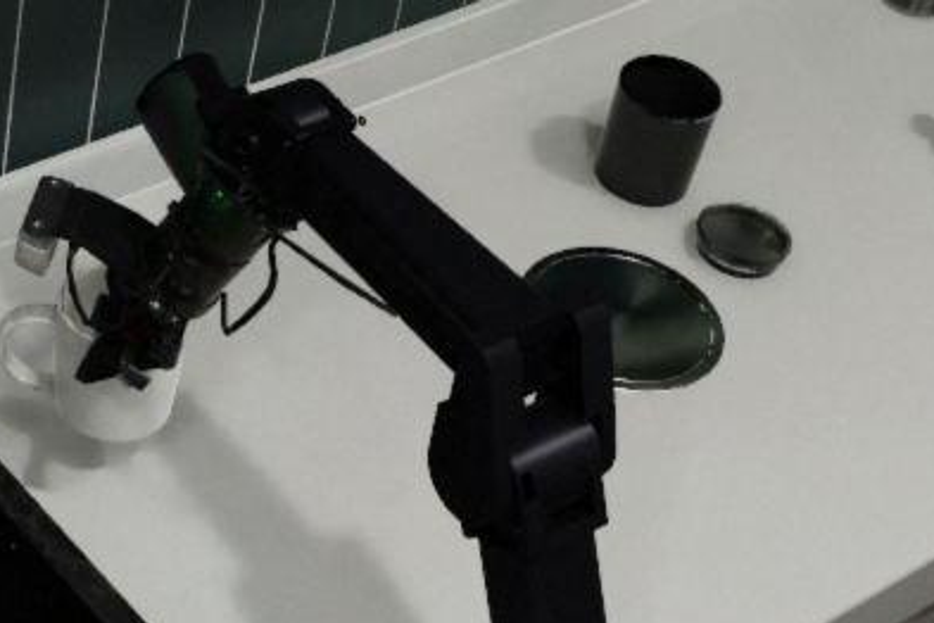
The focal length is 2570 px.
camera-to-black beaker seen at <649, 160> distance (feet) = 7
